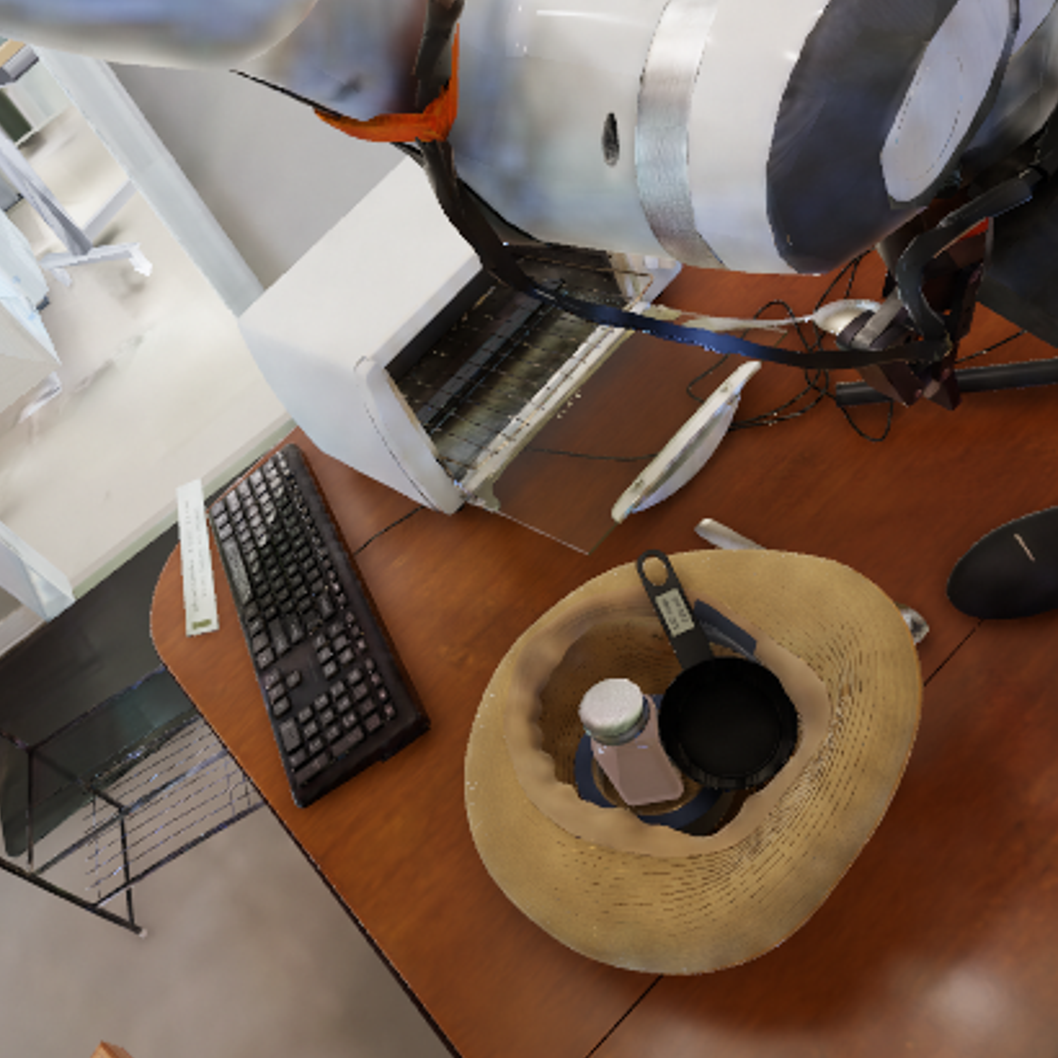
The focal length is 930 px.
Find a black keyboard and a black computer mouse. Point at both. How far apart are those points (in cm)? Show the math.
Black keyboard: at (336, 700), depth ~ 82.1 cm
Black computer mouse: at (1020, 579), depth ~ 60.5 cm
Gap in the image plane ~ 48.1 cm
Depth gap = 82.1 - 60.5 = 21.6 cm
Distance = sqrt(gap in the image plane**2 + depth gap**2) = sqrt(48.1**2 + 21.6**2) = 52.7 cm
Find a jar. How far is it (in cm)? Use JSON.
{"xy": [654, 770], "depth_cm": 61.2}
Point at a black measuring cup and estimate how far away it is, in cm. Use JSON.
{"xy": [757, 734], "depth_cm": 60.8}
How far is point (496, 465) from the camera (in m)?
0.884
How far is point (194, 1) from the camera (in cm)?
14.6
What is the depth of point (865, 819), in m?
0.470
